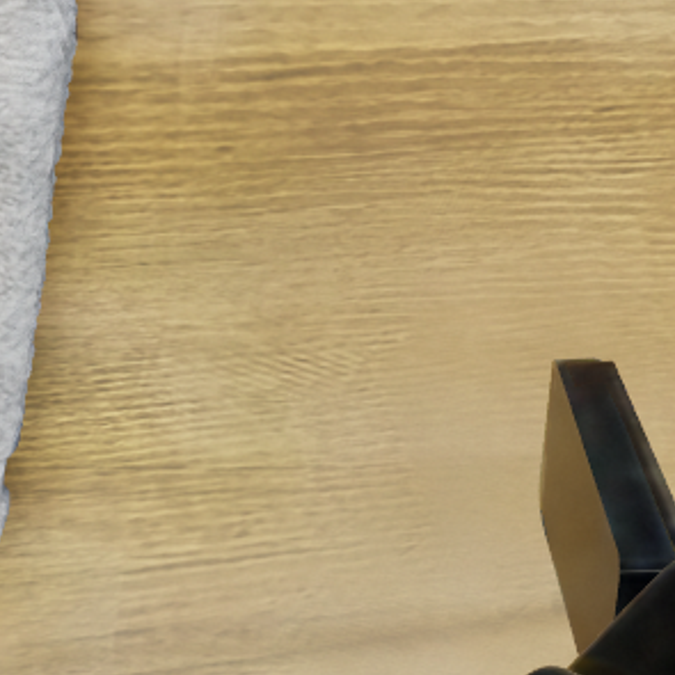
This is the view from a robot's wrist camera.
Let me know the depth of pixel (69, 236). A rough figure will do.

17 in.

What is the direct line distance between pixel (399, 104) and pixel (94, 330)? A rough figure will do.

4 in.

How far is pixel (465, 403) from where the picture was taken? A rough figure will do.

19 in.

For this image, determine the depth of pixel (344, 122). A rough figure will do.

17 in.

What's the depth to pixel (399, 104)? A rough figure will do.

17 in.

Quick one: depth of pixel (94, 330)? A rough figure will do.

17 in.

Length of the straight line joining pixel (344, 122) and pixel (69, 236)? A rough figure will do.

3 in.

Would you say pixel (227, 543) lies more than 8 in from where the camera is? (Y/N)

Y.

